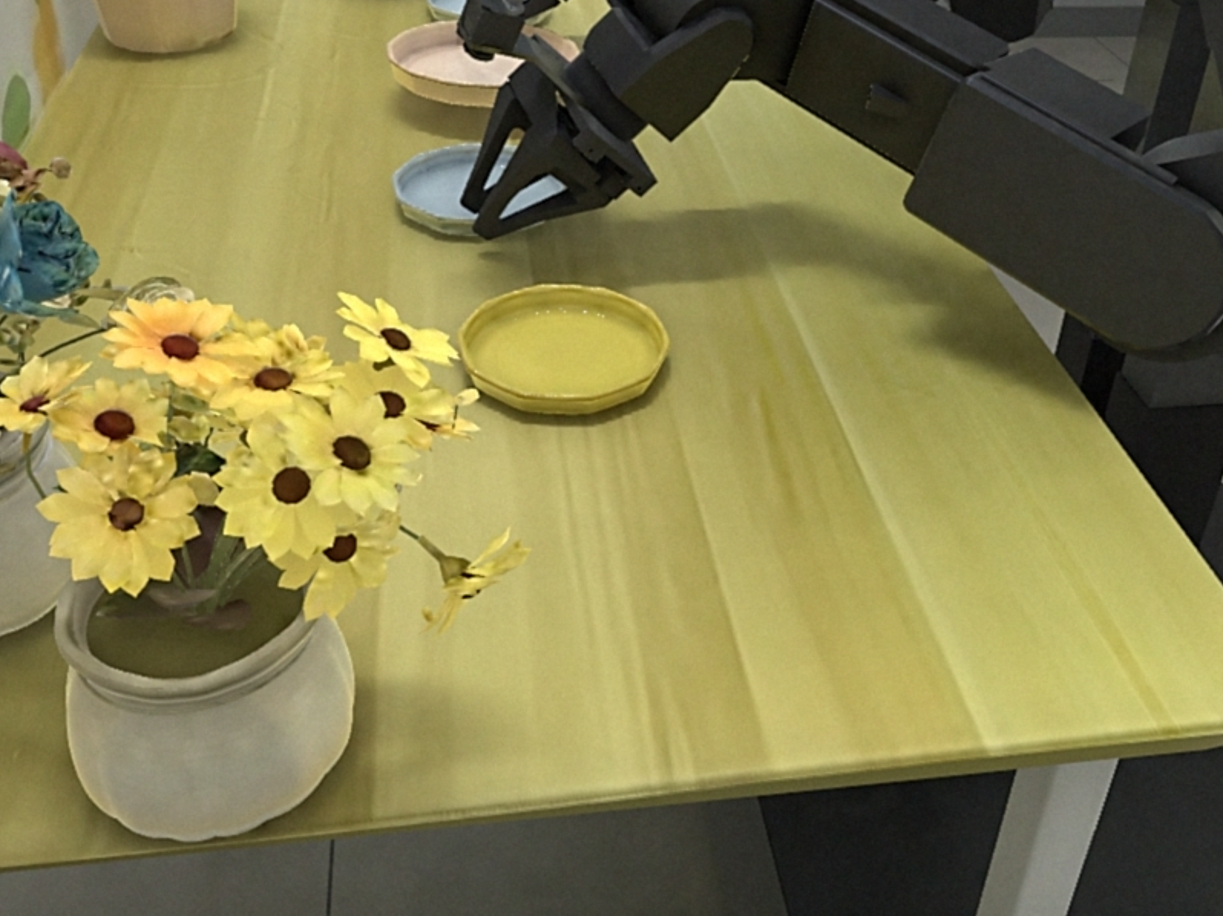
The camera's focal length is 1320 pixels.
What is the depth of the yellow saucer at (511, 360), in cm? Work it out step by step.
True span ≈ 10.8 cm
Edge pixels: (460, 349), (668, 349)
Apparent span = 668 - 460 = 208 px
Distance = focal length · true span / apparent span = 1320 · 10.8 / 208 = 68.5 cm
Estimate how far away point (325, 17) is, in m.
1.108
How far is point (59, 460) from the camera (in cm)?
51.5
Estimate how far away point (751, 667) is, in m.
0.518
